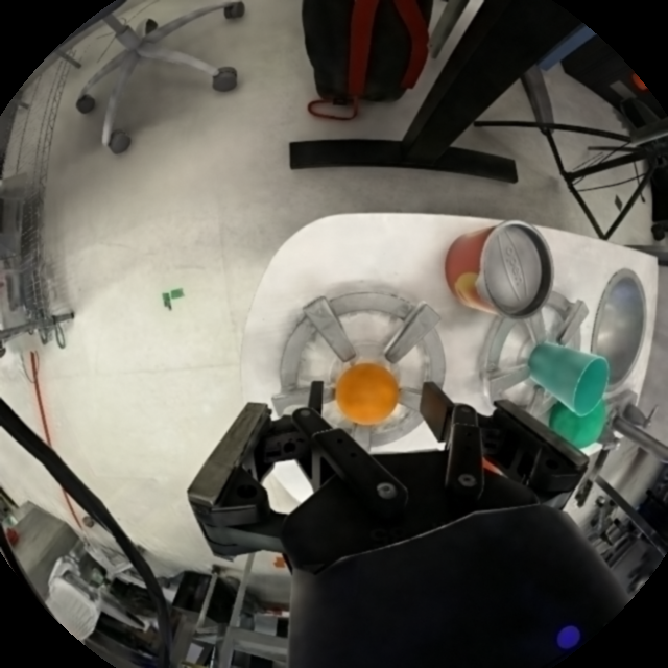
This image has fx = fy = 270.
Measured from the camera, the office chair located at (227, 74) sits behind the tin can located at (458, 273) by 26.9 cm.
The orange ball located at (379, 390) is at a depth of 16.4 cm.
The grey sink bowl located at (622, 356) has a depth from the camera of 24.5 cm.
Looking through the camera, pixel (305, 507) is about 6.7 cm away.
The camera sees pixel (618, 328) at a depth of 25.6 cm.
